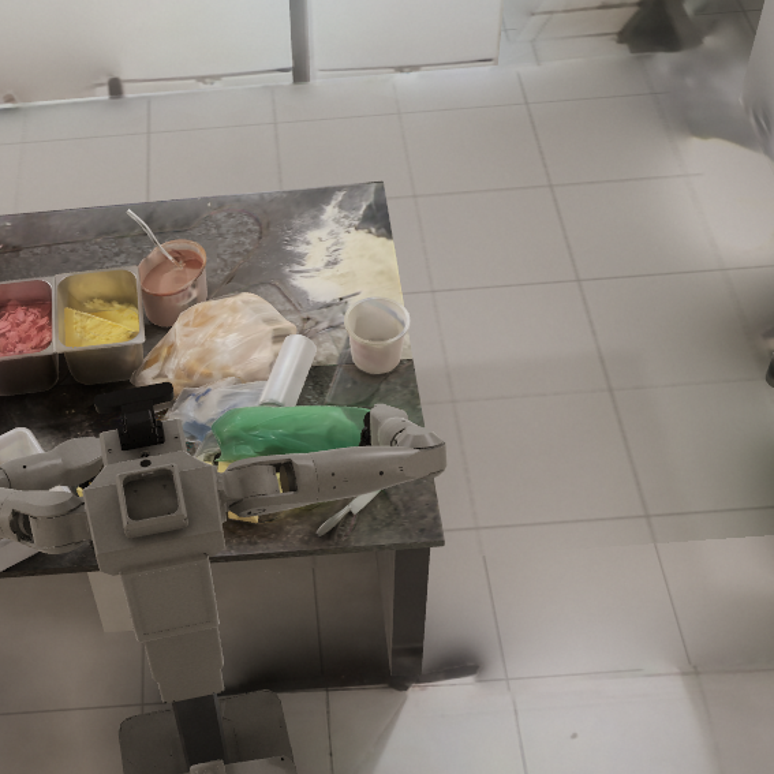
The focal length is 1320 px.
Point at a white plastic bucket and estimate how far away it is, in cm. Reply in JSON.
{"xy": [387, 331], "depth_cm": 407.1}
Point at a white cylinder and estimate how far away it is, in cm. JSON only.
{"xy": [294, 369], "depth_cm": 391.5}
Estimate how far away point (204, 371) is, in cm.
393.9
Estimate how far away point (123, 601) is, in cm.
436.7
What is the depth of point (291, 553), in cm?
362.4
